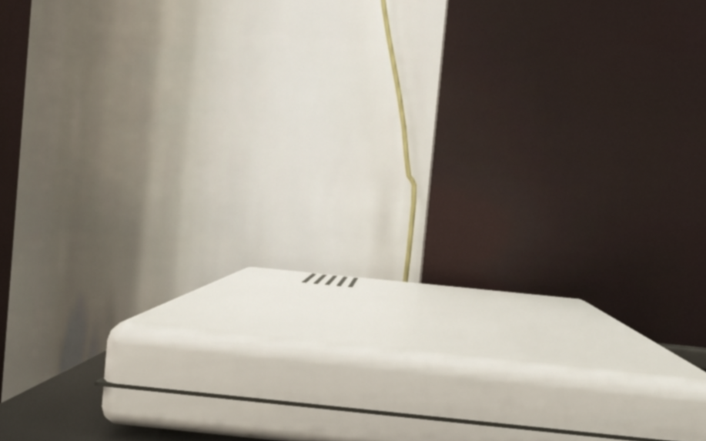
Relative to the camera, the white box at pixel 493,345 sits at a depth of 16 centimeters.
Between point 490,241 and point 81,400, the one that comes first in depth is point 81,400.
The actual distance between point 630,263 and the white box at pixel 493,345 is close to 15 centimeters.
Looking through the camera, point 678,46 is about 26 centimeters away.
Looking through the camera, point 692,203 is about 27 centimeters away.
